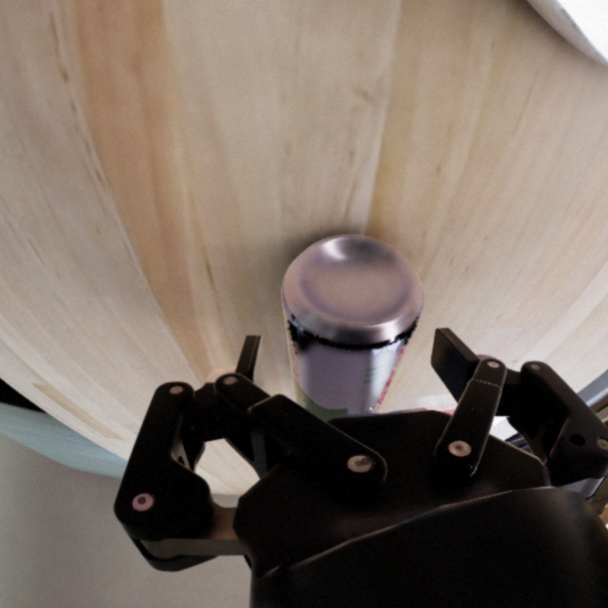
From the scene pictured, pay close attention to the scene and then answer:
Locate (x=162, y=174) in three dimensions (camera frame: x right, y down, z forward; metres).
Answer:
(-0.051, -0.047, 0.105)

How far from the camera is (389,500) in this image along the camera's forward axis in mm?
64

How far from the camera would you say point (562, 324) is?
0.657 ft

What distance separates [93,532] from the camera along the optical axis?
804mm

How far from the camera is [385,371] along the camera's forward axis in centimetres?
12.0

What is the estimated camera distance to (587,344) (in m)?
0.23

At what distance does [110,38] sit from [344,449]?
13.2cm

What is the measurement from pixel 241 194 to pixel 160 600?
48.89 inches

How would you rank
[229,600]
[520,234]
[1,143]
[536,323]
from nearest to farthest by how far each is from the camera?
[1,143] < [520,234] < [536,323] < [229,600]

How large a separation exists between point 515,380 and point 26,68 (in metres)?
0.21

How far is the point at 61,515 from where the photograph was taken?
2.665 feet

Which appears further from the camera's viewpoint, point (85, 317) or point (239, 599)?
point (239, 599)

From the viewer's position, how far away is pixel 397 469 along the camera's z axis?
0.07 m

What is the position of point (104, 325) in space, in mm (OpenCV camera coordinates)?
(-122, 13, 177)

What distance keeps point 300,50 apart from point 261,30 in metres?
0.01

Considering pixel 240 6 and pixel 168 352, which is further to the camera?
pixel 168 352

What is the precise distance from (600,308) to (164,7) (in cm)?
31.3

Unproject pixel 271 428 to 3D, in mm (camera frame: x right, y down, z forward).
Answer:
(-9, 33, 83)

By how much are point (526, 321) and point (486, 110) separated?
159 mm

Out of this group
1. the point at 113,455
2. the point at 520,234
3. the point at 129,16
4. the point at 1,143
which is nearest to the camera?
the point at 129,16

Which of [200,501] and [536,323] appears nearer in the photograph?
[200,501]

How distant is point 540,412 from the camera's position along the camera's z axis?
0.10 m

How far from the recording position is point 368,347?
4.00 inches
